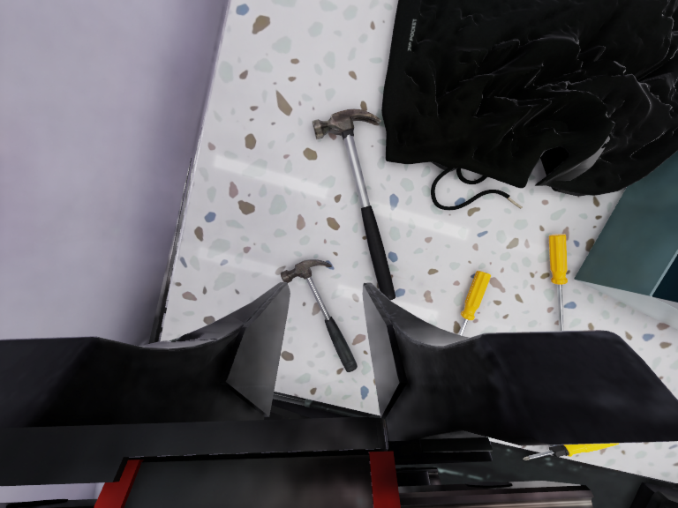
The side offset from the fingertips to the yellow screwdriver at pixel (x=482, y=280) works out to 20 cm right.
Relative to my fingers, the spot at (x=311, y=167) is on my left.
The separation between the fingertips and the spot at (x=587, y=29) measures 38 cm.
